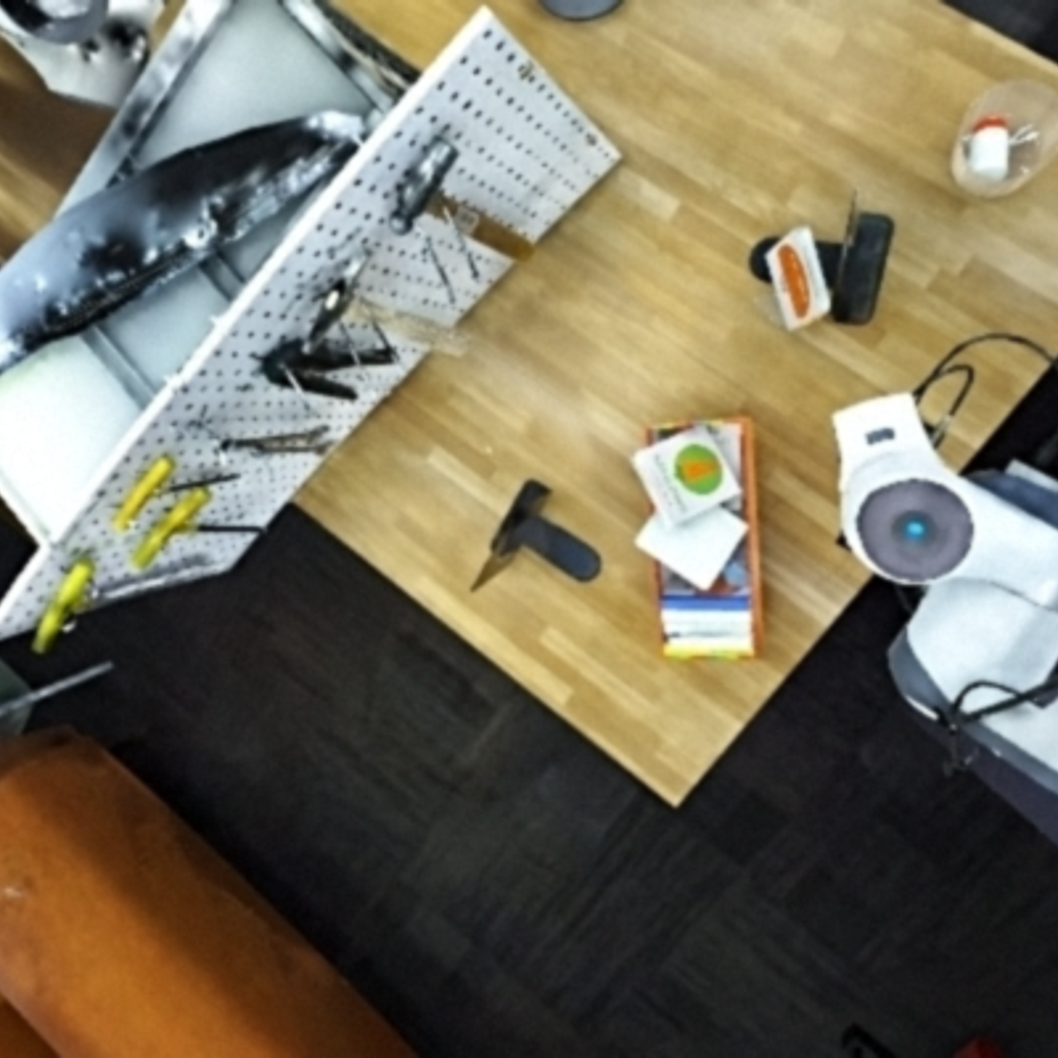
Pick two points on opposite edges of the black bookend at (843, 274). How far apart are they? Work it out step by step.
True span ≈ 12.0 cm
Endpoints: (833, 318), (859, 211)
Span in pixels = √((859 − 833)² + (318 − 211)²) = 110 px
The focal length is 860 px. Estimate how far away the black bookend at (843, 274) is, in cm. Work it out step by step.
Depth = focal length × true span ÷ span in pixels = 860 × 12.0 ÷ 110 = 93.8 cm
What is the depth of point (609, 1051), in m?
2.058
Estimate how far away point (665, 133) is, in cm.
99.0
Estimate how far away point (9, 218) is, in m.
1.346
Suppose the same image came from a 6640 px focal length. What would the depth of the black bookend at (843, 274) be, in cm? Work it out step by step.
Depth = focal length × true span ÷ span in pixels = 6640 × 12.0 ÷ 110 = 724.4 cm
